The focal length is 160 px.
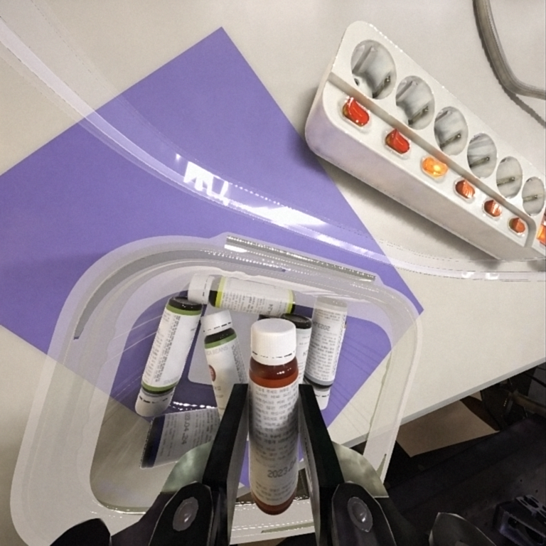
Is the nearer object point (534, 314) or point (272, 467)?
point (272, 467)

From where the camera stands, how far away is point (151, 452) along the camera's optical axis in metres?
0.091

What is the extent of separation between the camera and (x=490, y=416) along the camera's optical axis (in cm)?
30.2

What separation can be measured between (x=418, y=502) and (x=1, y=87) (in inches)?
20.59

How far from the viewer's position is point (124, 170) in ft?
0.380

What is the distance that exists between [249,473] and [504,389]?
1.532 feet

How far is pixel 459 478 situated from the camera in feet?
0.651

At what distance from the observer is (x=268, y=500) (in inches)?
2.61

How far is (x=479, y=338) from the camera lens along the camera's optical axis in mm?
214

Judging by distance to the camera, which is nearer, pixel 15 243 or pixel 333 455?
pixel 333 455

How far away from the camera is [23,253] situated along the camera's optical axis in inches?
4.17

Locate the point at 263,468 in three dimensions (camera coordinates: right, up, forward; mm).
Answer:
(-4, -82, 67)

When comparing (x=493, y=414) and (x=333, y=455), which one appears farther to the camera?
(x=493, y=414)

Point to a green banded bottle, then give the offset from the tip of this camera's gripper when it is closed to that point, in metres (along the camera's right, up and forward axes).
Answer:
(153, 389), offset (-0.078, -0.010, 0.023)

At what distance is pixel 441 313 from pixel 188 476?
0.276m

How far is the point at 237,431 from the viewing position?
56mm

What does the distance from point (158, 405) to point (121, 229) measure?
12.7 centimetres

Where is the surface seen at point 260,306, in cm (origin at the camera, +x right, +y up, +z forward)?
(-0.9, -2.4, 11.7)
